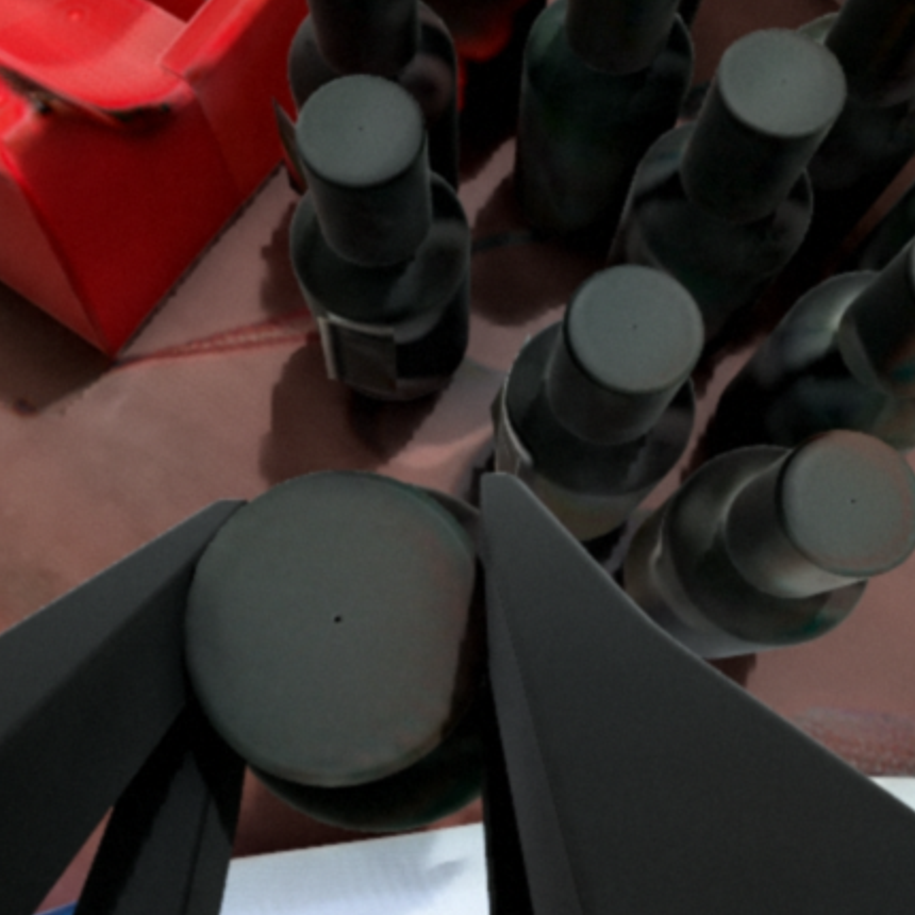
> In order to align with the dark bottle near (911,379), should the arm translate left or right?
right
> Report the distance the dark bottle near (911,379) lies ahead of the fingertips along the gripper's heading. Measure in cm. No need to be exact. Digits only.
7
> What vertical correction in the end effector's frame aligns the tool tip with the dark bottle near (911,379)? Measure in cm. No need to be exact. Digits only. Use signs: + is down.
2
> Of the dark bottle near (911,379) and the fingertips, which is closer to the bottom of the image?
the fingertips
